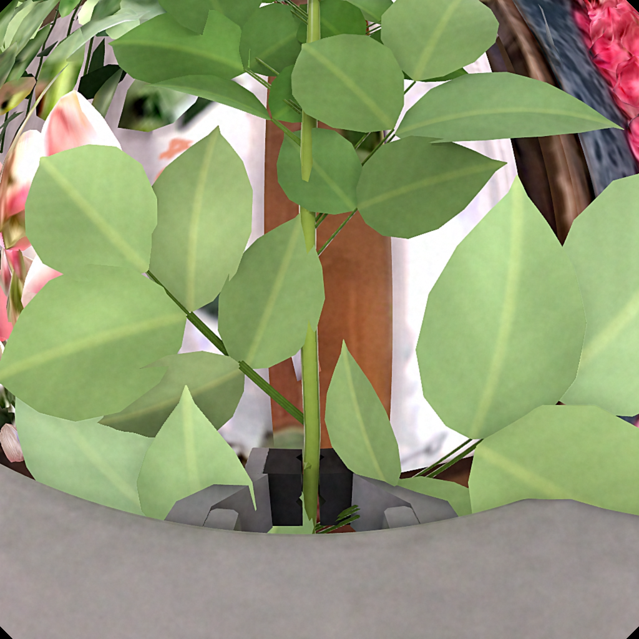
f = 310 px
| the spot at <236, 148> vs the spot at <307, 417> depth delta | 11 cm |
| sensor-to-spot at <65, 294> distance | 5 cm |
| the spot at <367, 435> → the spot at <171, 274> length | 6 cm |
